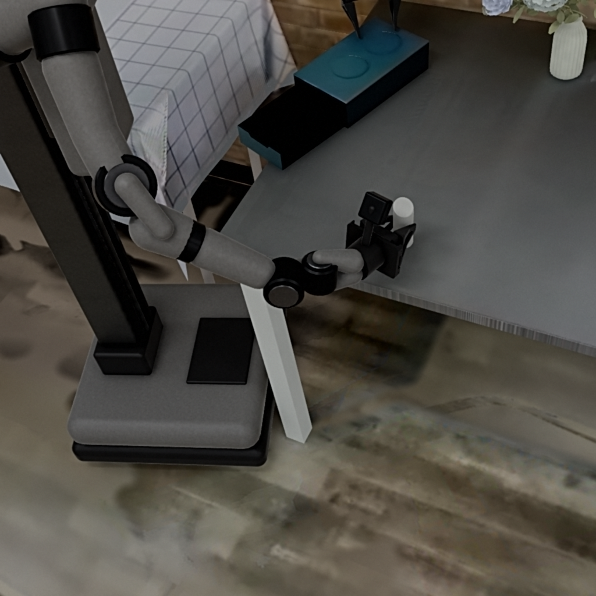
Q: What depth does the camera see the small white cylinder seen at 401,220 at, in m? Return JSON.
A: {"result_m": 1.4}
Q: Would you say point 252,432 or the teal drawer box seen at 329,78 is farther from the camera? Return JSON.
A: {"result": "point 252,432"}
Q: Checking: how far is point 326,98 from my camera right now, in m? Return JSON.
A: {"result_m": 1.8}
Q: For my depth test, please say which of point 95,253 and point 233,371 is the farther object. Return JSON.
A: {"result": "point 233,371"}
